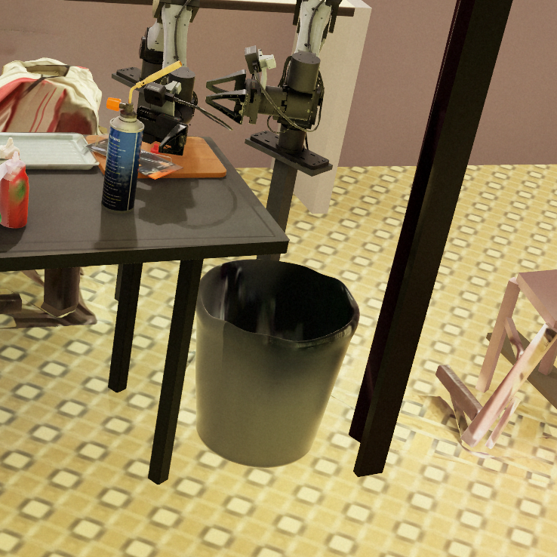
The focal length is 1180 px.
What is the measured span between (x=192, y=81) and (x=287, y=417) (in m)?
0.783

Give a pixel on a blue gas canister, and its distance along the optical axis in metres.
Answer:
(115, 194), 2.397 metres

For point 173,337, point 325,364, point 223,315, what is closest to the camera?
point 173,337

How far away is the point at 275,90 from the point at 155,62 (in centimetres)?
77.2

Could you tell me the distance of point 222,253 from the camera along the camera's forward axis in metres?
2.389

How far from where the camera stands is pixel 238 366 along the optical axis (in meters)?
2.631

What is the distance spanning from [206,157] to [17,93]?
0.587 metres

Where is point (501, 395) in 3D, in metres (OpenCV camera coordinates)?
(0.557, 0.291, 2.935)

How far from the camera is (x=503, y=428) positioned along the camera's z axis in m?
2.959

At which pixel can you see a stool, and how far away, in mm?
(555,301), 2972 mm

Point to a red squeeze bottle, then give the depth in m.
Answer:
(10, 217), 2.267 m

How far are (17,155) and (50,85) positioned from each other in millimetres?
771

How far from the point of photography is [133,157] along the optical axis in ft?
7.763

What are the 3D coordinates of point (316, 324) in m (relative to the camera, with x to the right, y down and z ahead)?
(0.093, 0.112, 2.903)

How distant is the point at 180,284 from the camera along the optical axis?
8.000 ft

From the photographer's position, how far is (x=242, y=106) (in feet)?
7.572

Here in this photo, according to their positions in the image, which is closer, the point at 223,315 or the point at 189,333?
the point at 189,333

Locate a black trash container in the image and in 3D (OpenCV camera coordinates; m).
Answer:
(280, 364), at (0.004, 0.190, 2.606)

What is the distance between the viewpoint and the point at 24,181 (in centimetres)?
225.1

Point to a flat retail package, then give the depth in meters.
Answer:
(147, 161), 2.623 meters

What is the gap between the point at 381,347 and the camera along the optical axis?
277.1 cm

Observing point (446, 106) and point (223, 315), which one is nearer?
point (446, 106)
